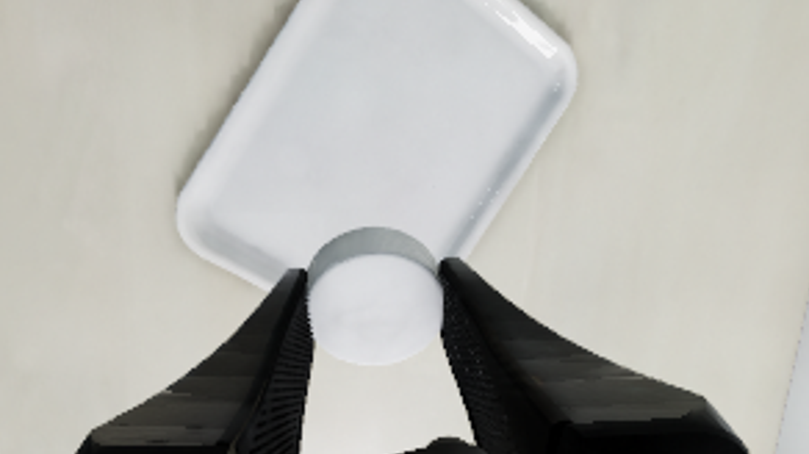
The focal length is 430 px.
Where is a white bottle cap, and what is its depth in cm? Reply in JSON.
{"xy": [375, 286], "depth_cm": 11.3}
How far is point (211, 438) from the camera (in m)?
0.055
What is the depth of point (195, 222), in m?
0.278
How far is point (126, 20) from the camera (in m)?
0.257
